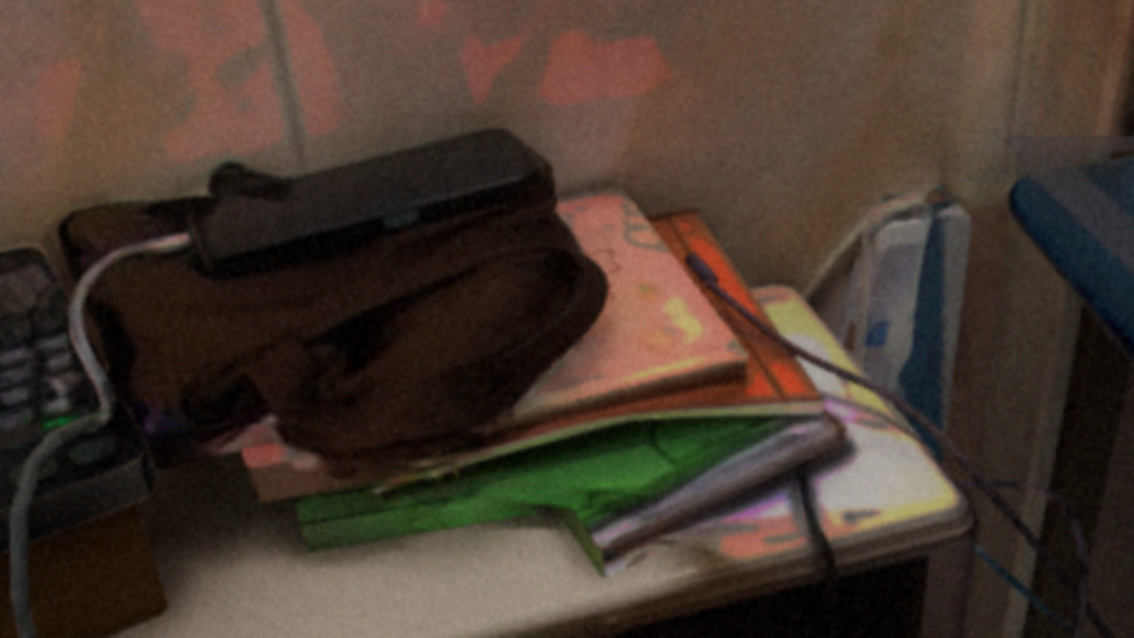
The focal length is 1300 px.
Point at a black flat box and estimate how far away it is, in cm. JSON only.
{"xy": [500, 180], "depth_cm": 62.7}
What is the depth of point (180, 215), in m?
0.65
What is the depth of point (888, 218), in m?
0.75
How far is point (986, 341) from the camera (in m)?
0.83
